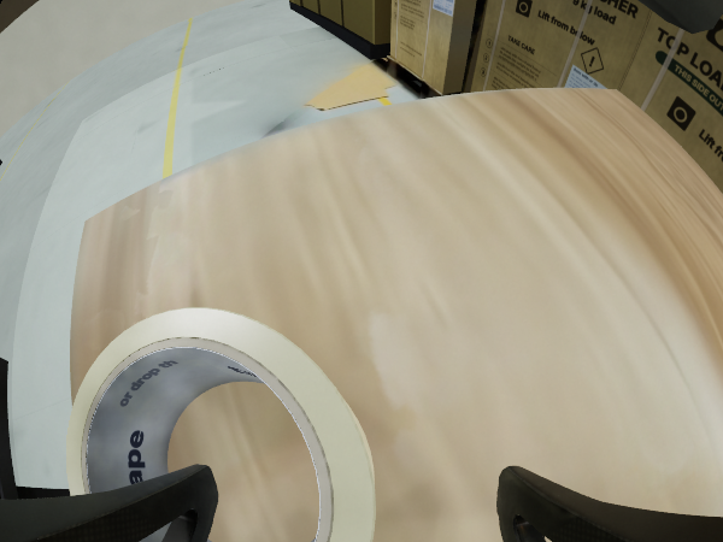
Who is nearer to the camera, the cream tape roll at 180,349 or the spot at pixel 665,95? The cream tape roll at 180,349.
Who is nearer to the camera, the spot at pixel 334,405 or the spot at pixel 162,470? The spot at pixel 334,405.
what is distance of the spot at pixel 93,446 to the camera Approximately 62 millimetres.
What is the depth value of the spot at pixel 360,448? Approximately 64 millimetres.
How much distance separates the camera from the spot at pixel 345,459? Approximately 63 millimetres.
